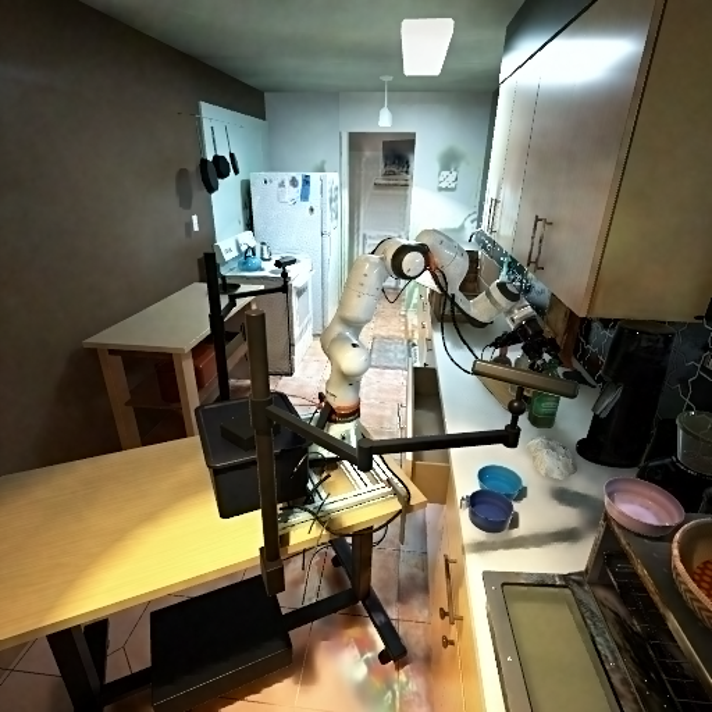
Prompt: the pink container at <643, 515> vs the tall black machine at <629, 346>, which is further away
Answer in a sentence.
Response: Of the pink container at <643, 515> and the tall black machine at <629, 346>, the camera is farther from the tall black machine.

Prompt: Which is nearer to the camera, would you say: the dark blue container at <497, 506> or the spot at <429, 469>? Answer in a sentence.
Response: Weighing the dark blue container at <497, 506> against the spot at <429, 469> for camera distance, the nearer is the dark blue container at <497, 506>.

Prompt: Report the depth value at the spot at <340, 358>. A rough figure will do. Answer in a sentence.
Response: Measured from the camera, the spot at <340, 358> is 1.2 m away.

